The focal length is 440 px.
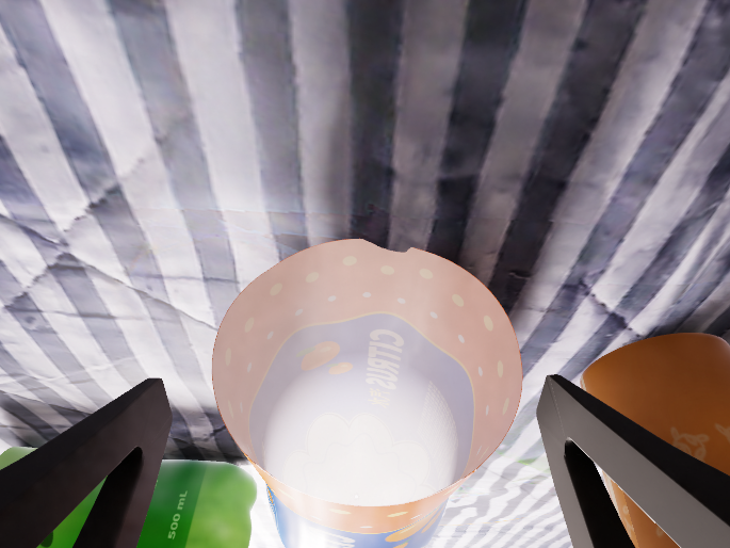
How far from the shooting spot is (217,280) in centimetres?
13.1

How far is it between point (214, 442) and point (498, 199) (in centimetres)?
19.9

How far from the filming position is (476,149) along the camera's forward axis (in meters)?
0.094

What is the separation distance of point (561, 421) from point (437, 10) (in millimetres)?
88

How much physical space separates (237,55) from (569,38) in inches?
2.42

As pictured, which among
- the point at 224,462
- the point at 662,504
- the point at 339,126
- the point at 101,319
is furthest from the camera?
the point at 224,462

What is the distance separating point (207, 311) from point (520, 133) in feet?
0.348

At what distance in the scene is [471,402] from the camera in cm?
12.3

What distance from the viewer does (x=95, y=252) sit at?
4.84 inches

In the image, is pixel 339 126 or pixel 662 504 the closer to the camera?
pixel 662 504

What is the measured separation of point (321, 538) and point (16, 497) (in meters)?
0.073

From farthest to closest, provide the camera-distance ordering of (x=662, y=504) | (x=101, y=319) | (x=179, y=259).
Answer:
(x=101, y=319)
(x=179, y=259)
(x=662, y=504)

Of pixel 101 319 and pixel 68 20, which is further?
pixel 101 319

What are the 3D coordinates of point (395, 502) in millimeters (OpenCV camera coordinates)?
(13, 96, 189)

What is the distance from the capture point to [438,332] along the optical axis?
13.0cm

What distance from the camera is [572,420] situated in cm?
9.4

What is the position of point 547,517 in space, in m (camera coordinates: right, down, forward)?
(0.157, 0.209, 0.380)

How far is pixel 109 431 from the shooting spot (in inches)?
3.26

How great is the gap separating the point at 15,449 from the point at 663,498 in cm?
27.2

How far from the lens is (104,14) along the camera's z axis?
7.6 centimetres

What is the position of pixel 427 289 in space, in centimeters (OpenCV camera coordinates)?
(1.8, 0.4, 12.3)

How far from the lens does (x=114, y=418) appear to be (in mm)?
84

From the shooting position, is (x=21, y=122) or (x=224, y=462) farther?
(x=224, y=462)
